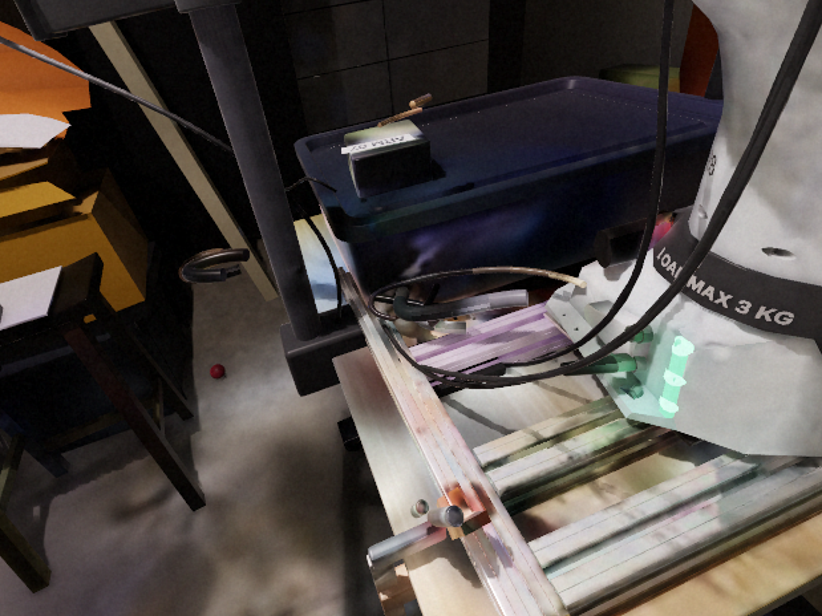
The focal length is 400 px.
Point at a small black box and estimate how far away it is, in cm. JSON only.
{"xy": [383, 158], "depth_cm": 48.9}
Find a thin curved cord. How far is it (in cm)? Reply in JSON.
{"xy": [481, 270], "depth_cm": 45.8}
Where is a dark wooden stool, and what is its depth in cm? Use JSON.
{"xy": [11, 547], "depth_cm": 93.3}
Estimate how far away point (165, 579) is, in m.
0.979
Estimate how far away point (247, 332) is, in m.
1.699
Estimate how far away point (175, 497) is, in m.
1.147
